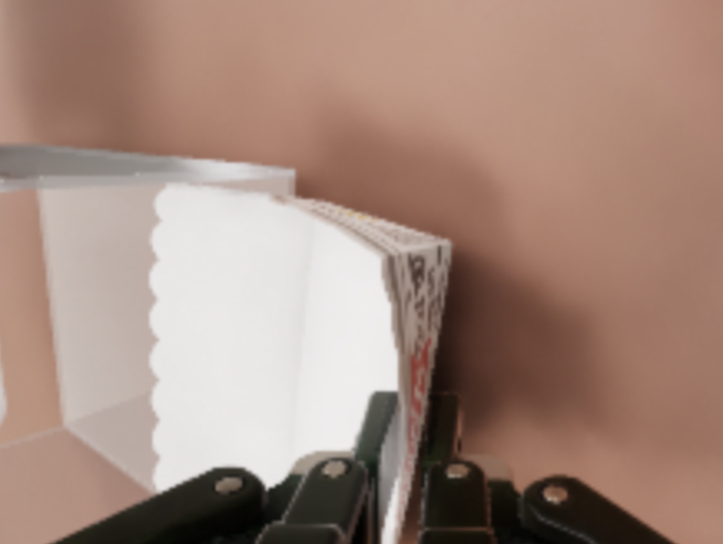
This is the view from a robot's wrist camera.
sensor-to-spot at (217, 44) distance = 22.9 cm
the spot at (333, 74) z-depth = 18.6 cm
camera-to-spot at (465, 263) distance = 16.0 cm
the spot at (615, 8) z distance from camera = 11.8 cm
true distance the spot at (446, 366) to the spot at (465, 263) = 3.2 cm
closer to camera (the spot at (446, 366) vs the spot at (452, 479)) = The spot at (452, 479)
3D distance between the spot at (492, 310) and the spot at (217, 44) = 14.6 cm
camera depth of the spot at (492, 310) = 15.6 cm
